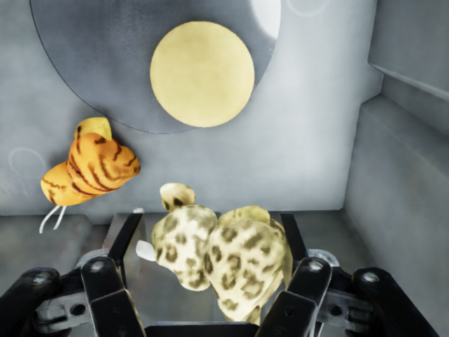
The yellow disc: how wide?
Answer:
7 cm
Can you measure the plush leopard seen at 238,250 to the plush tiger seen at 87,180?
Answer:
14 cm
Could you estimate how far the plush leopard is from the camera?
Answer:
14 cm
